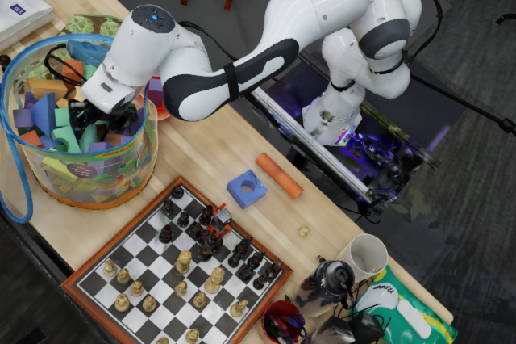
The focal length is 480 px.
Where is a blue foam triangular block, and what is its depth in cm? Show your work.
Location: (47, 113)
Endpoints: (42, 97), (44, 134)
Span in the image = sqrt((44 - 42)^2 + (134 - 97)^2) = 37 px
Real span: about 7.5 cm
Distance = focal length * real span / span in the image = 480 * 7.5 / 37 = 97.3 cm
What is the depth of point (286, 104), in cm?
159.2
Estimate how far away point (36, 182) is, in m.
1.127
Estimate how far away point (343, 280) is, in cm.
99.0
